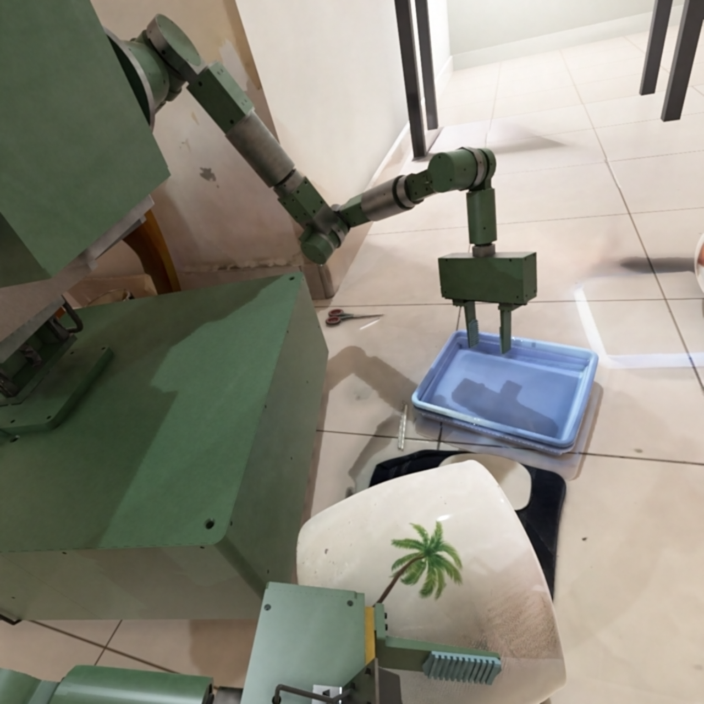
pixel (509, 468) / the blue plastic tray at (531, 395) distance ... 15.7 cm
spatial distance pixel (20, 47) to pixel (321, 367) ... 58.9 cm
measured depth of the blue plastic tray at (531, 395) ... 74.4 cm
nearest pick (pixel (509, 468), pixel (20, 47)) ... pixel (20, 47)
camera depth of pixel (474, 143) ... 190.9 cm
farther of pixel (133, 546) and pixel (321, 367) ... pixel (321, 367)
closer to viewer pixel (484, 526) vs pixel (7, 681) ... pixel (7, 681)
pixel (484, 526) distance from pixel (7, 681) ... 33.1 cm
